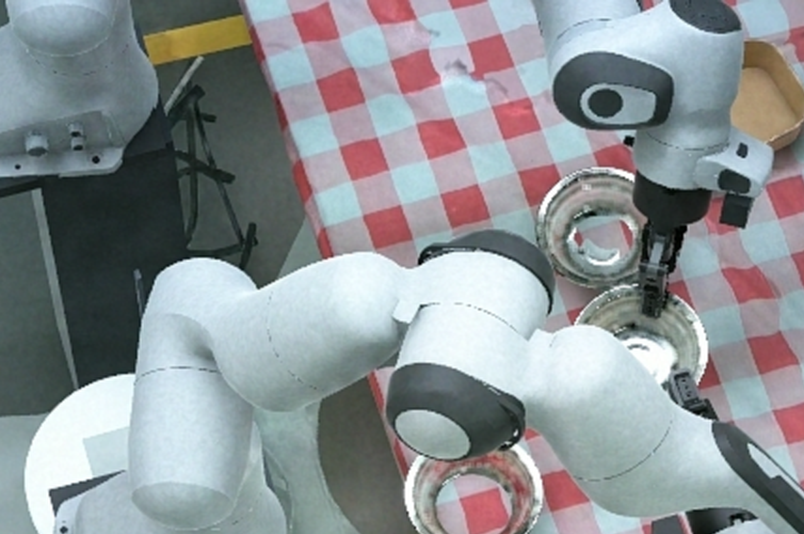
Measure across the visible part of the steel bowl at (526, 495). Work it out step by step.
True span ≈ 13.1 cm
Edges: (406, 511), (541, 496)
Apparent span = √((541 - 406)² + (511 - 496)²) = 136 px
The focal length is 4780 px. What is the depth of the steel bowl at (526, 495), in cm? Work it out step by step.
Depth = focal length · true span / apparent span = 4780 · 13.1 / 136 = 460.4 cm
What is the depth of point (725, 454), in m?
4.159
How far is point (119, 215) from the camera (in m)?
4.928
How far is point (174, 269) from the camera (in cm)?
433.0
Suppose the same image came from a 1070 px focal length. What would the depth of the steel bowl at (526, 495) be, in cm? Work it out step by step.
Depth = focal length · true span / apparent span = 1070 · 13.1 / 136 = 103.1 cm
